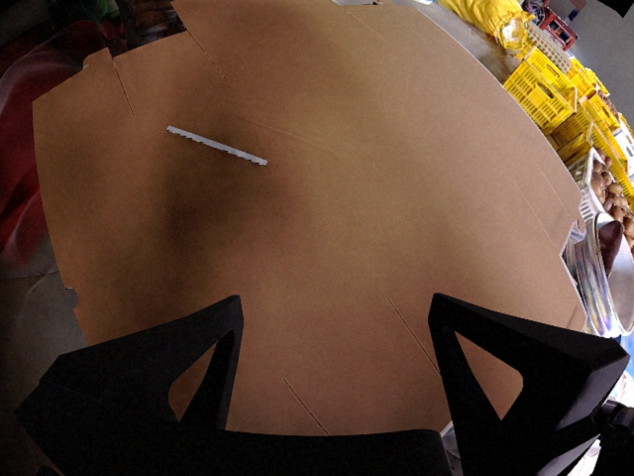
Comparing point column 235, row 405 with point column 360, row 291, the nearer to the camera is point column 235, row 405.
The distance between the lens and the white strip seen at column 222, row 147 is 11 inches.
In this image, the depth of point column 336, row 336 is roughly 10 inches.
The camera is separated from point column 115, row 210 by 9 inches.
Seen from the camera, point column 100, row 75 lies at a depth of 11 inches.
As for point column 430, row 172 and point column 544, row 443, the farther away is point column 430, row 172.
